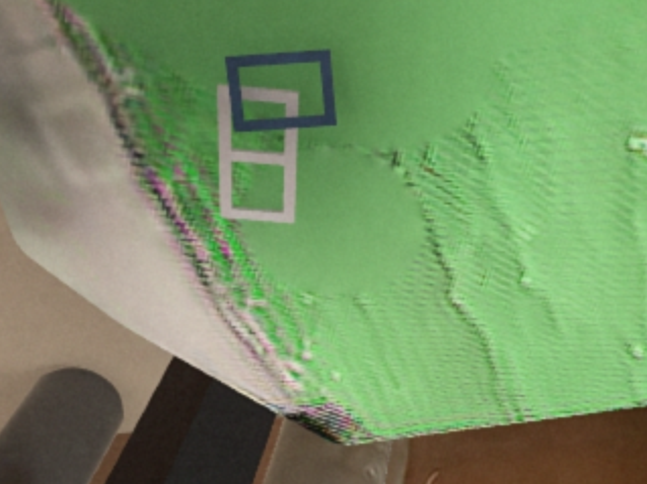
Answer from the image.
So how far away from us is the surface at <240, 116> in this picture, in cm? 17.5
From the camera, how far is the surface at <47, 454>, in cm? 79.5
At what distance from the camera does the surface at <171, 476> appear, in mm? 406
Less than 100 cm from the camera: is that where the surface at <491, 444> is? yes
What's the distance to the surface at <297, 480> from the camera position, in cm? 62.8
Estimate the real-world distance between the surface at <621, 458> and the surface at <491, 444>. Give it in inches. 4.1
